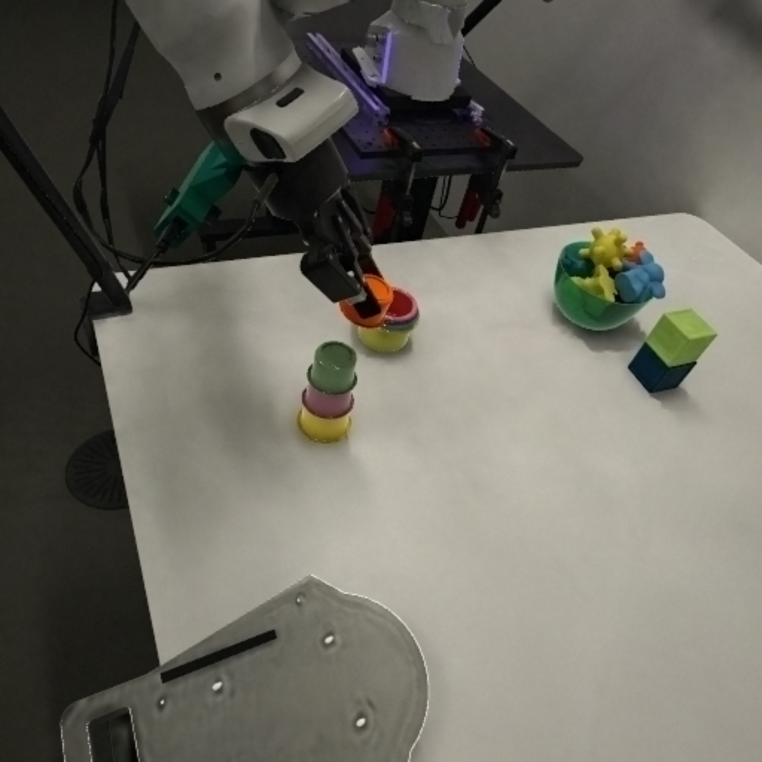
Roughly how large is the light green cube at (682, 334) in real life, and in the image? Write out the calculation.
Real size: about 7.5 cm
Endpoints: (660, 357), (700, 317)
Size in the image = sqrt((700 - 660)^2 + (357 - 317)^2) = 57 px
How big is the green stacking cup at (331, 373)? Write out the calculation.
Real size: about 5.8 cm
Endpoints: (331, 341), (331, 395)
Size in the image = 395 - 341 = 54 px
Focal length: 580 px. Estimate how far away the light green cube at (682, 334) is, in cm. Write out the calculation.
Distance from the camera = focal length * real size / size in the image = 580 * 7.5 / 57 = 76.3 cm
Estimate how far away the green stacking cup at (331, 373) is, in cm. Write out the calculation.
Distance from the camera = focal length * real size / size in the image = 580 * 5.8 / 54 = 62.3 cm
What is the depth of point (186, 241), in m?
1.862
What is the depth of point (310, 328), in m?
0.802
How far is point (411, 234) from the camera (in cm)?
113.4
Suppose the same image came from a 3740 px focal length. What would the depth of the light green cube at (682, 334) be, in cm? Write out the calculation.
Distance from the camera = focal length * real size / size in the image = 3740 * 7.5 / 57 = 492.1 cm
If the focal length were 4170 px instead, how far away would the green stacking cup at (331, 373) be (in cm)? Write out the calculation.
Distance from the camera = focal length * real size / size in the image = 4170 * 5.8 / 54 = 447.9 cm
